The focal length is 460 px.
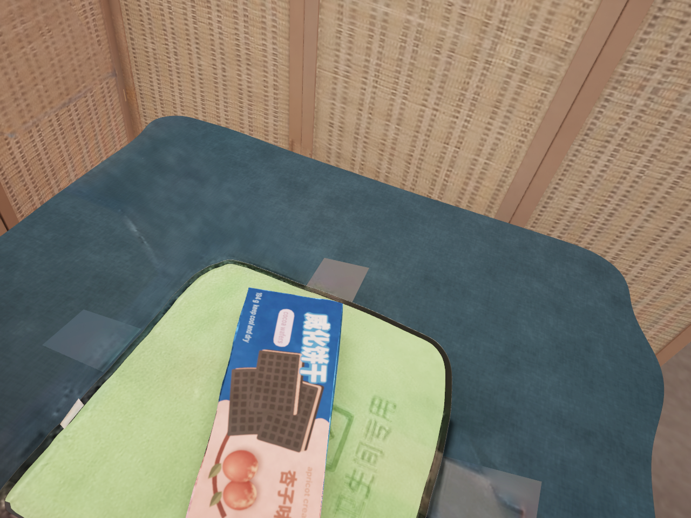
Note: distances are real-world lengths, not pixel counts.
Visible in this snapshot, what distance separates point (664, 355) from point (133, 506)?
1189 mm

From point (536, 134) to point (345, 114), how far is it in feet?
1.31

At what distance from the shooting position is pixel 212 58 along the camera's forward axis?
106.5 cm

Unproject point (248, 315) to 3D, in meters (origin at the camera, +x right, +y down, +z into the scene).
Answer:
(-0.089, 0.051, 0.418)

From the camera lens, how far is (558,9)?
709mm

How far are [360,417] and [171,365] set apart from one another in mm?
183

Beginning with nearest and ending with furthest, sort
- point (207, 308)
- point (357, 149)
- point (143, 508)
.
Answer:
point (143, 508) < point (207, 308) < point (357, 149)

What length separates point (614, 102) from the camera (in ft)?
2.49

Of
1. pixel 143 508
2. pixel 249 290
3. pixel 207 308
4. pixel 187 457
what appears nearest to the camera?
pixel 143 508

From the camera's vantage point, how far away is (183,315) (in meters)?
0.47

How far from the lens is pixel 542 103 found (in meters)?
0.80

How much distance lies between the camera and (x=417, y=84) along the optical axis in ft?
2.92

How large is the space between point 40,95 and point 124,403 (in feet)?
2.72

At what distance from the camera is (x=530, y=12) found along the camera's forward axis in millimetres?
729

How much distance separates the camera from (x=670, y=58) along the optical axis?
69.7cm

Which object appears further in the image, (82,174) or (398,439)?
(82,174)

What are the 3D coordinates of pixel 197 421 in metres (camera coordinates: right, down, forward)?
(-0.127, 0.140, 0.396)

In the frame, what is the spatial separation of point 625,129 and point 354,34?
0.52 metres

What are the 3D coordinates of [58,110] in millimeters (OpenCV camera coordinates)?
(-622, -322, 995)

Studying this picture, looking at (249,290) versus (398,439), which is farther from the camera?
(249,290)

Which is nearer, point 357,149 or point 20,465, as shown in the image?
point 20,465

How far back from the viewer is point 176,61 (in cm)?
110.9

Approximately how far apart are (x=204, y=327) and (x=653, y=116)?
2.542 feet
